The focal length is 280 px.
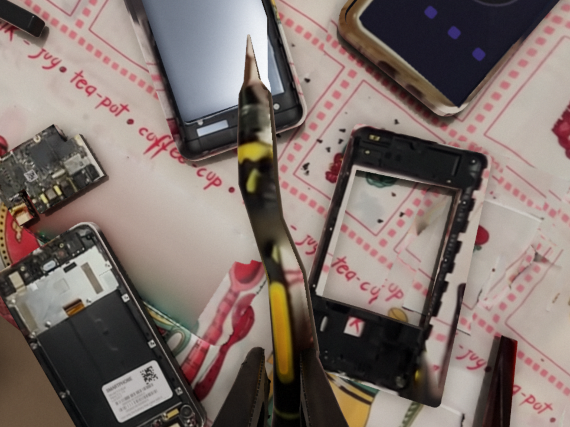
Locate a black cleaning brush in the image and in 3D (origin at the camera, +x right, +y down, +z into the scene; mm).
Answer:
[30,25], at (-147, -109, 158)

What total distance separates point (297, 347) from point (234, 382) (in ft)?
0.07

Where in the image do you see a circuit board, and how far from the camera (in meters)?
[50, 174], 0.167 meters

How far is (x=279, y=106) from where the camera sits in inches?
6.36

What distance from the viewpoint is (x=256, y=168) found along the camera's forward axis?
0.09m

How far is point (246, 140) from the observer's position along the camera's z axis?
0.283 feet

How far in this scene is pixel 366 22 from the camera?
158 mm

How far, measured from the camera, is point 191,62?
0.16 metres

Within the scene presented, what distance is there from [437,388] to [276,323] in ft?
0.46

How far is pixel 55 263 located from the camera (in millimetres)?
170

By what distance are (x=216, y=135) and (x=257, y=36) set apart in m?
0.06

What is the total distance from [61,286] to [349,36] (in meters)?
0.23

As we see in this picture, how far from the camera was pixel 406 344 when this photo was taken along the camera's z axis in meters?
0.16

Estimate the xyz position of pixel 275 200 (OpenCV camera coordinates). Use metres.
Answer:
(-0.003, -0.004, 0.088)

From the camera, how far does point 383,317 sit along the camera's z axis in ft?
0.54

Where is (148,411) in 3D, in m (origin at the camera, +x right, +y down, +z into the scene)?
(-0.083, 0.122, 0.170)
